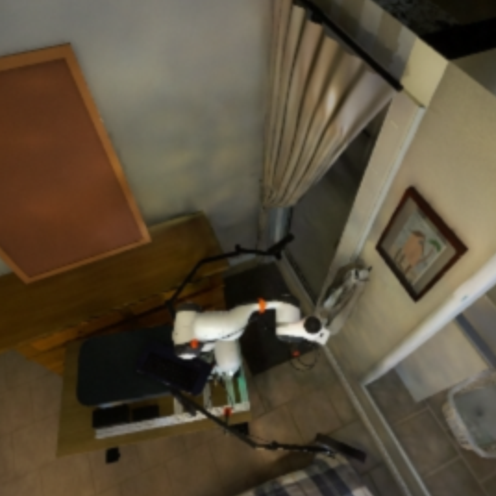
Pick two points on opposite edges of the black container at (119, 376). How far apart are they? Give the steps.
Physical size ~ 35.9 cm
Edges: (120, 333), (131, 401)
Apparent size = sqrt((131 - 120)**2 + (401 - 333)**2) = 69 px
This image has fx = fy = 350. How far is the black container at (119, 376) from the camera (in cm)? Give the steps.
Distance = focal length * physical size / apparent size = 350 * 35.9 / 69 = 182.1 cm
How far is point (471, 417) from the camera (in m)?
2.228
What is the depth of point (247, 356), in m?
2.772
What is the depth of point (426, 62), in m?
1.030
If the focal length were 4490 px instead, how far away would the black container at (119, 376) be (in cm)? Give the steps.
Distance = focal length * physical size / apparent size = 4490 * 35.9 / 69 = 2336.1 cm
